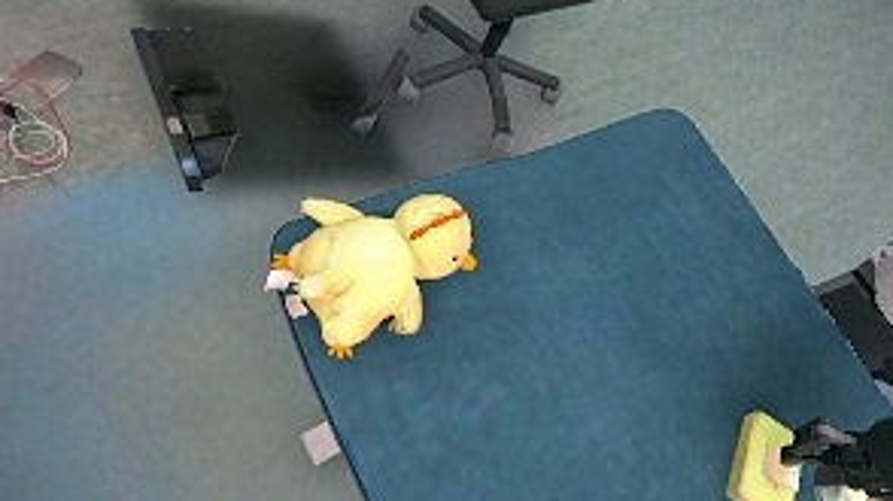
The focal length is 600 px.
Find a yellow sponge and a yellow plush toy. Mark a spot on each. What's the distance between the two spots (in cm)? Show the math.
Yellow sponge: pixel (751, 499), depth ≈ 69.5 cm
Yellow plush toy: pixel (338, 277), depth ≈ 58.8 cm
Difference across the image ≈ 52.9 cm
Depth difference = 69.5 - 58.8 = 10.7 cm
Straight-line distance = sqrt(difference across the image^2 + depth difference^2) = sqrt(52.9^2 + 10.7^2) = 54.0 cm
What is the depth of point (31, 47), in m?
1.47
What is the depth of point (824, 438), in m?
0.59
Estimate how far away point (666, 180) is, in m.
0.93
